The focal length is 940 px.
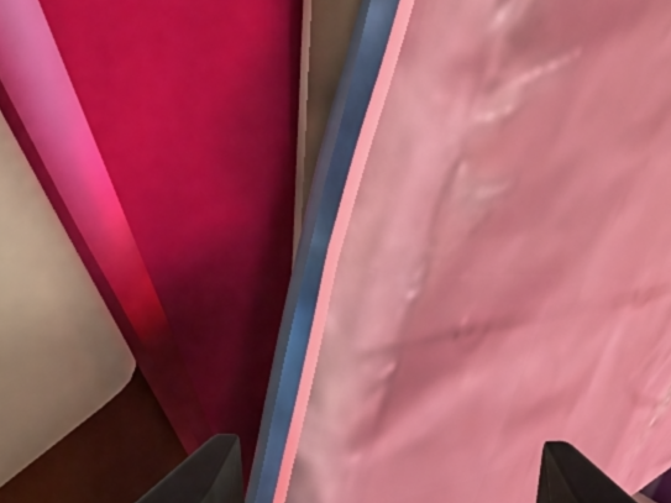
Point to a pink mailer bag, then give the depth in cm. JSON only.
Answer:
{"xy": [40, 92], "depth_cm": 19.2}

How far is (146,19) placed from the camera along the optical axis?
20.1 centimetres

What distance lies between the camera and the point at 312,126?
0.232 m

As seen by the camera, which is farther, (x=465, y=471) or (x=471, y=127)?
(x=465, y=471)

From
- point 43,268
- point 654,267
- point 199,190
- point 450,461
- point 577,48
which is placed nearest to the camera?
point 43,268

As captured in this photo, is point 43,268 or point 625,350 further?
point 625,350

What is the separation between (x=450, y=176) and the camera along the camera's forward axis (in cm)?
20.5

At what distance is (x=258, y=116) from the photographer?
237 millimetres

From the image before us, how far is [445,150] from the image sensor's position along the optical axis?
0.200 metres

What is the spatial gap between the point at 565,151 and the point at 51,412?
0.136 m

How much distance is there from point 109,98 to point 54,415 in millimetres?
72

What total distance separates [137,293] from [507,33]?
0.360ft

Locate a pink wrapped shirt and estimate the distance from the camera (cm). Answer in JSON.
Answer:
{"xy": [624, 176], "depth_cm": 25.6}

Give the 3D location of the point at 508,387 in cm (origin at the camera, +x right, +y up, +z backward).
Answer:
(4.9, -3.8, -26.2)

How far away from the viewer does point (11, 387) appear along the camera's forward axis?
0.655 ft

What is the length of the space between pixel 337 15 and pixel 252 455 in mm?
151

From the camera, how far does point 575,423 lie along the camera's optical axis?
30.6cm

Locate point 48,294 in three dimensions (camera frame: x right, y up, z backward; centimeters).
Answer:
(-5.9, -0.9, -19.6)

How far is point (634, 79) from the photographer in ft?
0.773
